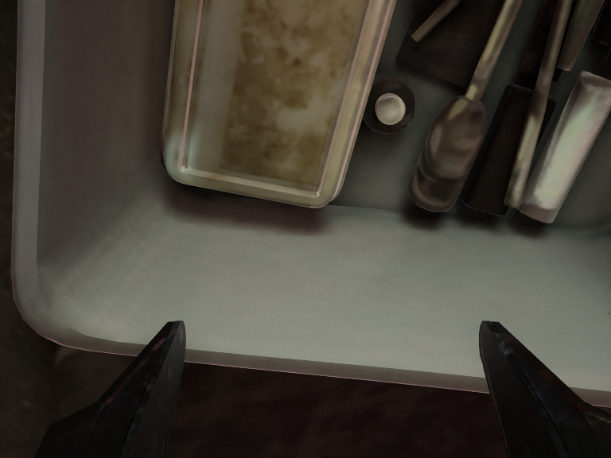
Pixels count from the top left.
What's the depth to the thin brown stick at (422, 31)?
a: 85.4 cm
b: 169.0 cm
c: 43.1 cm
d: 21.8 cm

d: 21.8 cm

Where along the depth axis is the white tube at (574, 130), counting from the camera?
a: 10.4 cm
b: 22.6 cm

b: 22.6 cm

Along the viewing direction, how far away is the surface at (452, 335)?
a: 18.3 cm
b: 12.0 cm

a: 18.3 cm

Determine whether the long tapered strip at (583, 10) or the surface at (555, 410) is closer to the camera.
a: the surface at (555, 410)
b: the long tapered strip at (583, 10)

a: the surface at (555, 410)

Range to the surface at (134, 276)?
a: 18.6 cm
b: 34.2 cm

a: 18.6 cm

Work out how far the surface at (431, 248) is from the camera's viewpoint.
a: 111.0 cm
b: 23.0 cm
c: 50.5 cm
d: 244.0 cm

b: 23.0 cm

distance camera the surface at (574, 28)
a: 20.9 cm
b: 40.7 cm

a: 20.9 cm

i need the depth for the surface at (585, 68)
a: 10.8 cm
b: 23.1 cm

b: 23.1 cm

